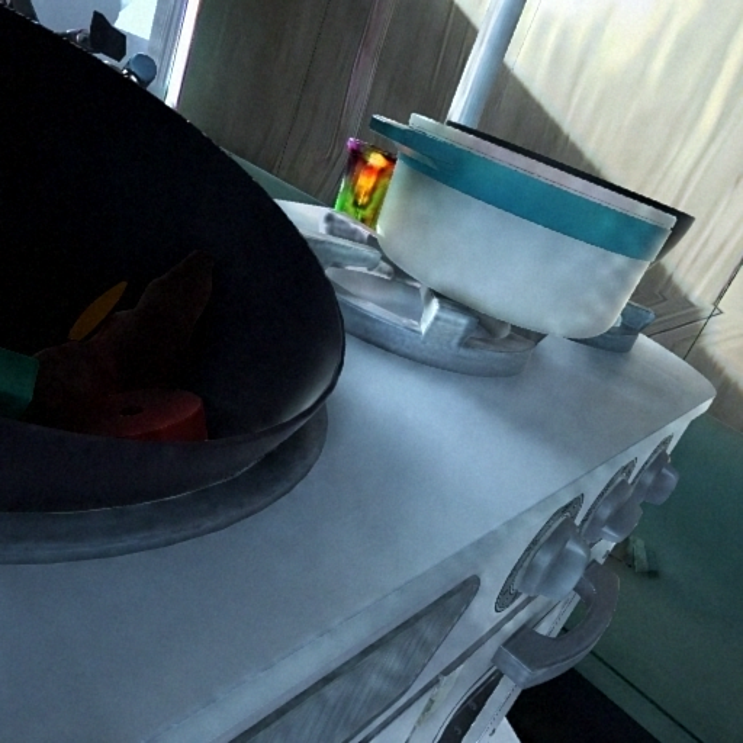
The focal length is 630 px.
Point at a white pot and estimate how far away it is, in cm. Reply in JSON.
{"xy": [495, 231], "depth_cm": 23.6}
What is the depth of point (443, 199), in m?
0.244
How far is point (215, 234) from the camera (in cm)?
23.1
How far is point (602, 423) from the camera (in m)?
0.271
